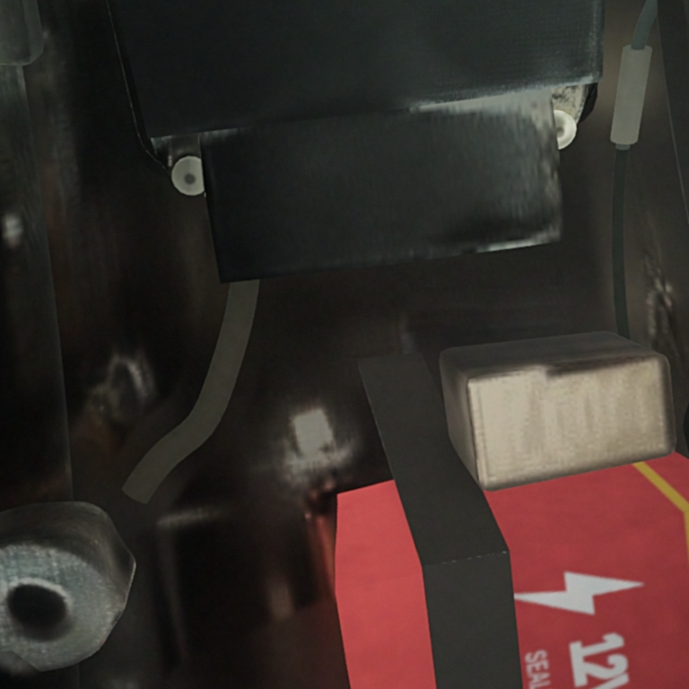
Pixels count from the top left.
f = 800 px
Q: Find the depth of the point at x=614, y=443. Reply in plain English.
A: From the viewpoint of this photo, the point at x=614, y=443 is 19 cm away.
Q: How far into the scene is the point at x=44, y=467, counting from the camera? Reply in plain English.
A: In this image, the depth of the point at x=44, y=467 is roughly 18 cm.
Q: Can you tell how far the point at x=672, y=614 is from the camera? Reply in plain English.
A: The camera sees the point at x=672, y=614 at a depth of 19 cm.
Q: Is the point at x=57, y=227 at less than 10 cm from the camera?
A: no
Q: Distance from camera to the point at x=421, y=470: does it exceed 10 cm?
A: yes
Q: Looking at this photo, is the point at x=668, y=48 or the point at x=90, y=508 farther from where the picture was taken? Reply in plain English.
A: Out of the point at x=668, y=48 and the point at x=90, y=508, the one further from the camera is the point at x=668, y=48.
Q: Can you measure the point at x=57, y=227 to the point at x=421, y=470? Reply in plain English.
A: The distance of the point at x=57, y=227 from the point at x=421, y=470 is about 13 cm.
